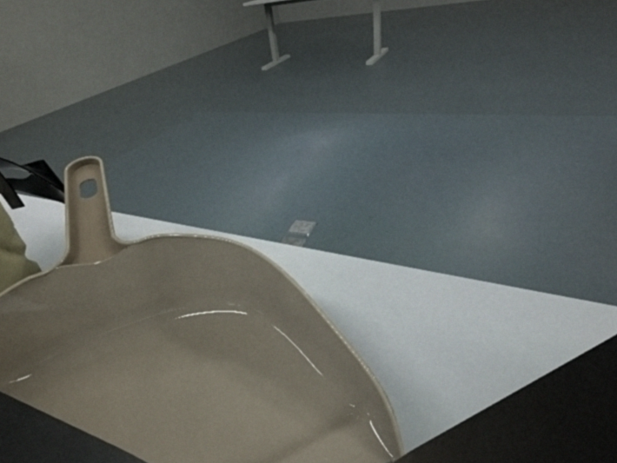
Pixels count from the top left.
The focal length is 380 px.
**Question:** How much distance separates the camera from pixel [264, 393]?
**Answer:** Maybe 21.9cm.

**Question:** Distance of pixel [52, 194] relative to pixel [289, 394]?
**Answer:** That's roughly 28.5cm.

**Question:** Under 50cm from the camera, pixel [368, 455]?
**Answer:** Yes.

